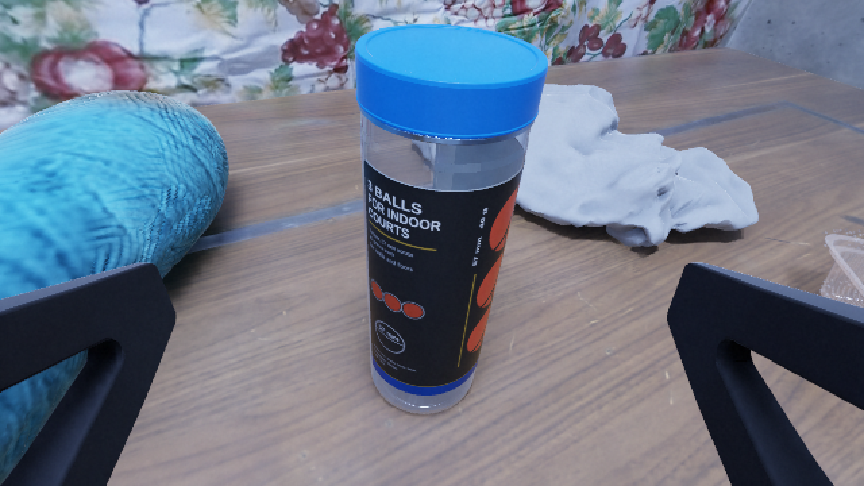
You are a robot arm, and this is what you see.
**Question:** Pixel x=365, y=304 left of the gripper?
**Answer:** Yes.

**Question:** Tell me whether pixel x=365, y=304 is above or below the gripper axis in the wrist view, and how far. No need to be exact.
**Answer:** Just 14 cm down.

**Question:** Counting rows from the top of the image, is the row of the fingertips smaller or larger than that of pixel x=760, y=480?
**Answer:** The row number is smaller for the fingertips.

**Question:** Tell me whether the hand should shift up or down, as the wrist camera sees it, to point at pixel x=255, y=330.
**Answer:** Down from the camera's view.

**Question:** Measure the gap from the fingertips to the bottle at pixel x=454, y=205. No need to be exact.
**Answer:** It measures 6 cm.

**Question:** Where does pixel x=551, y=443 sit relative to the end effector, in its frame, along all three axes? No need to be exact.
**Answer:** 7 cm right, 16 cm down and 7 cm forward in the hand's frame.

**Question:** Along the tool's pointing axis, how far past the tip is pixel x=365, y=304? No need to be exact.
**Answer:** 16 cm in the pointing direction.

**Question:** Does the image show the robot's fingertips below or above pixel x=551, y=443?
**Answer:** The robot's fingertips appear above pixel x=551, y=443 in the image.

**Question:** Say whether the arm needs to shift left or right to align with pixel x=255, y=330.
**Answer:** Left.

